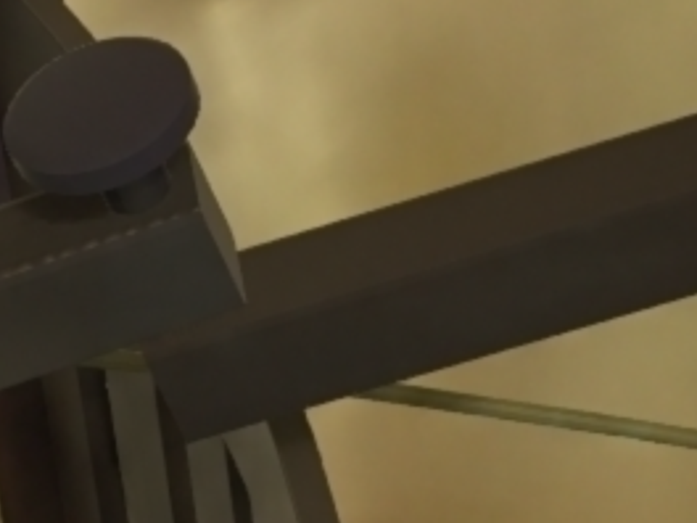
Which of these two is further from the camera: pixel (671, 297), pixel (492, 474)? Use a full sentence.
Measured from the camera, the farther of pixel (671, 297) and pixel (492, 474) is pixel (492, 474).
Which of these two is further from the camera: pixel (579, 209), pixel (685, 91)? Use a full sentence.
Measured from the camera, the farther of pixel (579, 209) and pixel (685, 91) is pixel (685, 91).
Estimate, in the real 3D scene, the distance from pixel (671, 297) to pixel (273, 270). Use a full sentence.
Taking depth into account, pixel (671, 297) and pixel (273, 270) are 7.1 centimetres apart.
